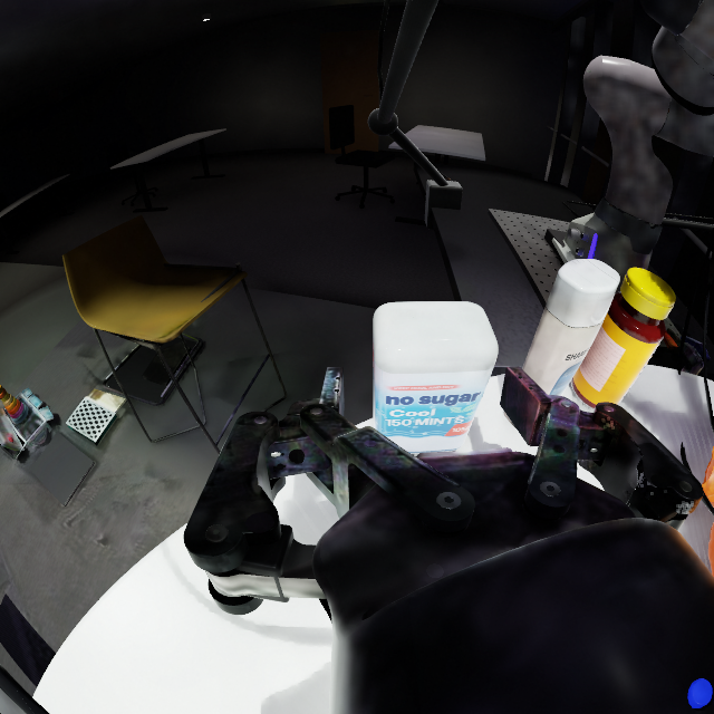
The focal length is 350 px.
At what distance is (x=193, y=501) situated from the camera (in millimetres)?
1207

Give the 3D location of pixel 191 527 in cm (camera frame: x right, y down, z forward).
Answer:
(-3.6, 3.7, 6.4)

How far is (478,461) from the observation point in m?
0.09

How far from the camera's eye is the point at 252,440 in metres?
0.10

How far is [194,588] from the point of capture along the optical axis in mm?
155

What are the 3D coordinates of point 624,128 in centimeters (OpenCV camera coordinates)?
(38.7, -33.1, 32.1)

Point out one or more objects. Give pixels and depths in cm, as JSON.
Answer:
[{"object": "yellow chair", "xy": [125, 301], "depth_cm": 96.1}, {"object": "shampoo bottle", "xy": [549, 372], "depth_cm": 18.0}, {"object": "mint container", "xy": [454, 368], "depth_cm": 15.2}, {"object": "dark gray square slab", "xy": [55, 472], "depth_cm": 120.2}, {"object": "white perforated square", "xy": [86, 423], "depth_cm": 140.6}]

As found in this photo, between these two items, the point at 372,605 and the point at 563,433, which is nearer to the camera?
the point at 372,605

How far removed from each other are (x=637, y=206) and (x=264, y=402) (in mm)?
1532

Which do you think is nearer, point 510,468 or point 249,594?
point 249,594

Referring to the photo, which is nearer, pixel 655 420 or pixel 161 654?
pixel 161 654

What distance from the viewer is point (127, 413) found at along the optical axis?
4.926 feet

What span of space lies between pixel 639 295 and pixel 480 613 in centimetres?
22.1

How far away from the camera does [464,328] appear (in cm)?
15.5

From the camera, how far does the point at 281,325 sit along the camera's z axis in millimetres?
1956

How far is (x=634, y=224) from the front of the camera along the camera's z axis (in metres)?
0.39

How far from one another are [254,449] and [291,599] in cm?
12.1

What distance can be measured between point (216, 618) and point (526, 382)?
20.1 centimetres
